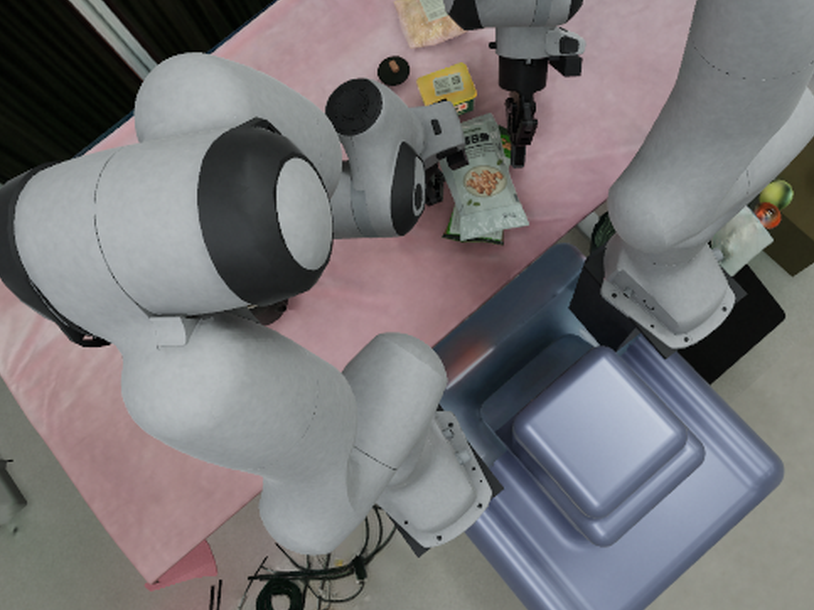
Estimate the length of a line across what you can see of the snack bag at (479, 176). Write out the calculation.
Actual span ≈ 10.6 cm
Endpoints: (448, 185), (508, 169)
Apparent span = √((508 - 448)² + (185 - 169)²) = 62 px
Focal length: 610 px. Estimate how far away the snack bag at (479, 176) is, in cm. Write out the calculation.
Distance = focal length × actual span / apparent span = 610 × 10.6 / 62 = 104.3 cm
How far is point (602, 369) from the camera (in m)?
0.960
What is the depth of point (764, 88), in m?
0.502
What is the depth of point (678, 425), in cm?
93.9
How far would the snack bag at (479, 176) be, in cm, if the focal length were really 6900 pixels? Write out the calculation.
Distance = focal length × actual span / apparent span = 6900 × 10.6 / 62 = 1179.7 cm
